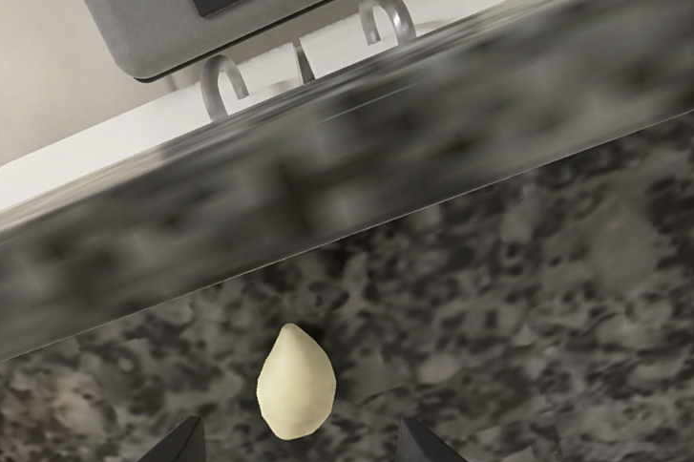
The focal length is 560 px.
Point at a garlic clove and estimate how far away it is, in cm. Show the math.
Pixel: (288, 409)
Opposite edges: (274, 433), (319, 345)
Size in the image = √((319 - 274)² + (433 - 345)²) = 99 px
True size ≈ 2.5 cm
Depth = focal length × true size / size in the image = 560 × 2.5 / 99 = 14.1 cm
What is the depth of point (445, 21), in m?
0.29
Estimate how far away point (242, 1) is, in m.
0.70
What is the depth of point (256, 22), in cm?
72.5
